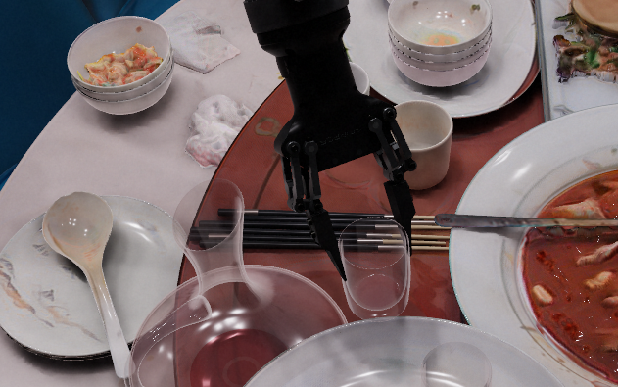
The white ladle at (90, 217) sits 1.34 m from the camera.
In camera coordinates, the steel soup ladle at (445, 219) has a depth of 1.15 m.
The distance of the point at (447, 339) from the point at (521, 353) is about 0.06 m.
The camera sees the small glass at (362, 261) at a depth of 1.01 m.
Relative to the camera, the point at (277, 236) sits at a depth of 1.27 m.
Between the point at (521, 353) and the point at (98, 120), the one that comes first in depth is the point at (521, 353).
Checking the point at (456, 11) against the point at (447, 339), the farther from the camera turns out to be the point at (456, 11).
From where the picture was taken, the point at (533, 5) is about 1.43 m away.
